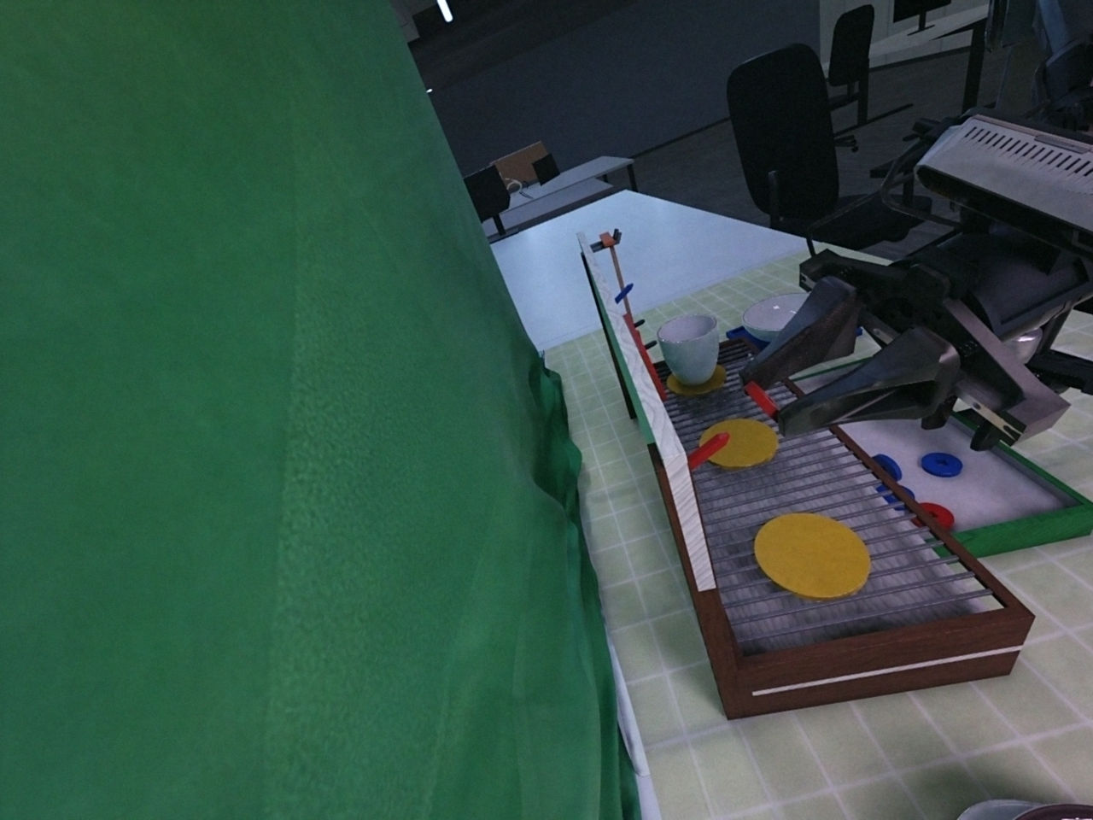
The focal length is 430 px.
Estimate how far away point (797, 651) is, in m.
0.280
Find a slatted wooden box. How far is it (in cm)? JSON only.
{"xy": [885, 613], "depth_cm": 28.2}
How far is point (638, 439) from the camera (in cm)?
62.4
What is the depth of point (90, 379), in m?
0.097
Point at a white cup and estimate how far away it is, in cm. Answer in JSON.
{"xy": [681, 348], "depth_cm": 51.1}
